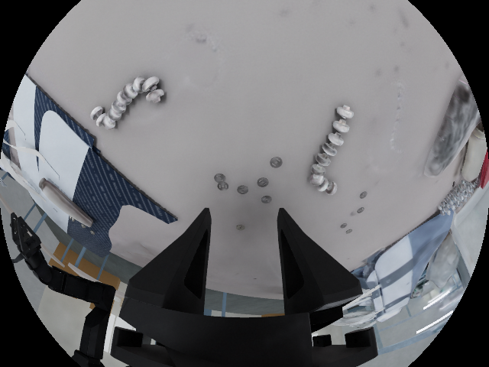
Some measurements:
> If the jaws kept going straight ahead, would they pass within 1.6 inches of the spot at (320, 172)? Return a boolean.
False
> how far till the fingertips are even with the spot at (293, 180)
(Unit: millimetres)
~60 millimetres
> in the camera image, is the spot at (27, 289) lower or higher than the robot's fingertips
Lower
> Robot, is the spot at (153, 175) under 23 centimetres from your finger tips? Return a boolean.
True
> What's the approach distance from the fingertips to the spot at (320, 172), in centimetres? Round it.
~4 centimetres
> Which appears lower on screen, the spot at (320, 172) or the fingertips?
The fingertips
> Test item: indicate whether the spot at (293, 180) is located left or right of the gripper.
Right
